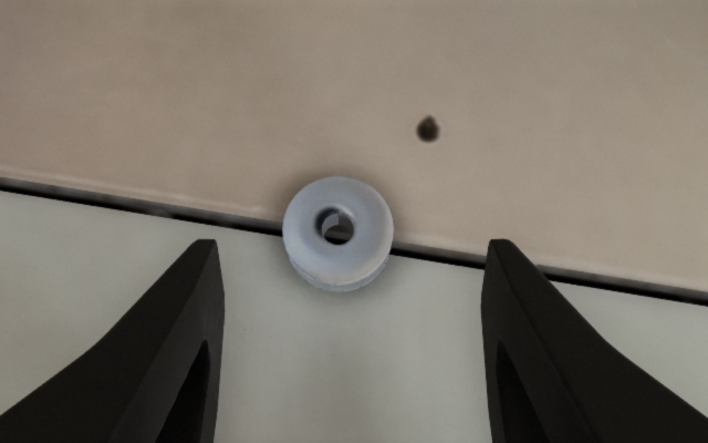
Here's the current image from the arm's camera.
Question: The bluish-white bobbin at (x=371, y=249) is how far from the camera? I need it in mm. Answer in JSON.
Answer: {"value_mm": 156}

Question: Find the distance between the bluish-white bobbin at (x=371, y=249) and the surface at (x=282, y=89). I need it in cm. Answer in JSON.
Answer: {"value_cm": 4.3}

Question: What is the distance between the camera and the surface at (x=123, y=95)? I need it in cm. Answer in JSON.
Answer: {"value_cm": 17.6}

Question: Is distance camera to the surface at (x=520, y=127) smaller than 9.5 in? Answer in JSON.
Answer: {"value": true}

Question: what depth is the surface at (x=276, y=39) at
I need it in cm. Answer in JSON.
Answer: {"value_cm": 17.9}

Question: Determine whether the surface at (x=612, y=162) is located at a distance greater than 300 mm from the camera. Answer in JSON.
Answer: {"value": false}

